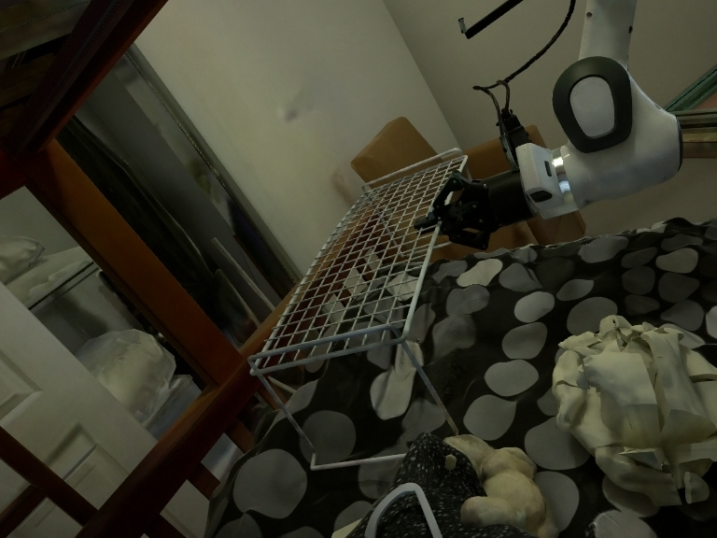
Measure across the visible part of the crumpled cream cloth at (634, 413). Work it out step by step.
Actual size ~ 17.3 cm
Endpoints: (634, 326), (634, 491)
Size in pixels = 491 - 326 = 165 px
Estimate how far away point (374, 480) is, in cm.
70.0
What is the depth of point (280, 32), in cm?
225.9
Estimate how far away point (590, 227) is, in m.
2.436
